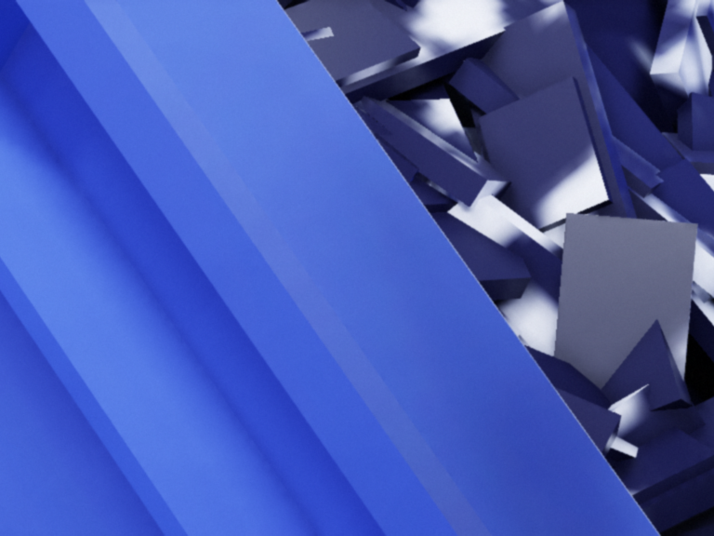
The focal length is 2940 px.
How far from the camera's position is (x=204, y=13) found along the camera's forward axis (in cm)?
31.5

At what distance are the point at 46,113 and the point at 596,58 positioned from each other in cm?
15.4

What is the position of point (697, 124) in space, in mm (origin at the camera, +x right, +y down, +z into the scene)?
(57, -24, 490)

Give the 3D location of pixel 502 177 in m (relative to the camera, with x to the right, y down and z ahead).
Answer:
(0.023, -0.014, 0.462)

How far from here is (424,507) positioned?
0.299 m

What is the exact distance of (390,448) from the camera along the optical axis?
0.984ft

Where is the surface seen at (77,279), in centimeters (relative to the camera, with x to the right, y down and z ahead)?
(-3.3, 0.1, 34.8)

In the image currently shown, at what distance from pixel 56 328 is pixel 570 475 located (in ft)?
0.231

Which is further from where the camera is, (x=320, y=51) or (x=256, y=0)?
(x=320, y=51)

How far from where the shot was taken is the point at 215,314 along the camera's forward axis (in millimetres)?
344

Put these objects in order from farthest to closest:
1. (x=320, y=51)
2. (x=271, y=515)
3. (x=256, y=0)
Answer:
(x=320, y=51) → (x=271, y=515) → (x=256, y=0)

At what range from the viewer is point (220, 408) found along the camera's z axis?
0.347 metres

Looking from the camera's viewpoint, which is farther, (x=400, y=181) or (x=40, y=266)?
(x=40, y=266)

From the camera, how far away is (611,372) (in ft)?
1.474

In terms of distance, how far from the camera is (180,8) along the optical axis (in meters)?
0.314

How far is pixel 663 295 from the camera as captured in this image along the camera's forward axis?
448mm

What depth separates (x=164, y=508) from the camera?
1.109 feet

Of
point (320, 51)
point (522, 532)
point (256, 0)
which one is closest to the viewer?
point (522, 532)

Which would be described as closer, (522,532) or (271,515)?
(522,532)

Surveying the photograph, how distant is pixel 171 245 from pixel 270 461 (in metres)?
0.028

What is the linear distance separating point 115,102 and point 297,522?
2.32 inches

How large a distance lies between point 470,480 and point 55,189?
3.12 inches

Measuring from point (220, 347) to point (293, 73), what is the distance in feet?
0.140
